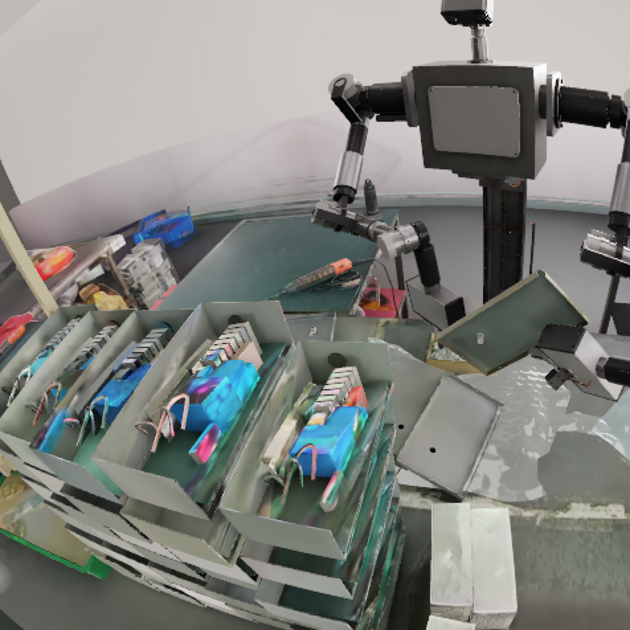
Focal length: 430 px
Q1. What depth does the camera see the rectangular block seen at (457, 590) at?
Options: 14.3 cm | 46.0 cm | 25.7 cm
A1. 46.0 cm

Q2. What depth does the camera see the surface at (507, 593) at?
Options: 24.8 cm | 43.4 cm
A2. 43.4 cm

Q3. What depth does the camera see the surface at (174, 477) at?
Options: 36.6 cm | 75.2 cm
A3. 36.6 cm

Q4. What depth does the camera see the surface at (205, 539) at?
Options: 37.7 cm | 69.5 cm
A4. 37.7 cm

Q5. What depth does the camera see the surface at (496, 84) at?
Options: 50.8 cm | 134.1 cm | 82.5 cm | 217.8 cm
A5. 82.5 cm

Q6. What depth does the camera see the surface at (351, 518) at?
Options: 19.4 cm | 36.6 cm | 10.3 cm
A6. 36.6 cm

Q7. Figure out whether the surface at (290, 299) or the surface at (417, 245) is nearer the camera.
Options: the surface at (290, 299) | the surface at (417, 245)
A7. the surface at (417, 245)

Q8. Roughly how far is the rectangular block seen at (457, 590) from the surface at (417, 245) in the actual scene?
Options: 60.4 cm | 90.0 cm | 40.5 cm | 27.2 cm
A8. 60.4 cm

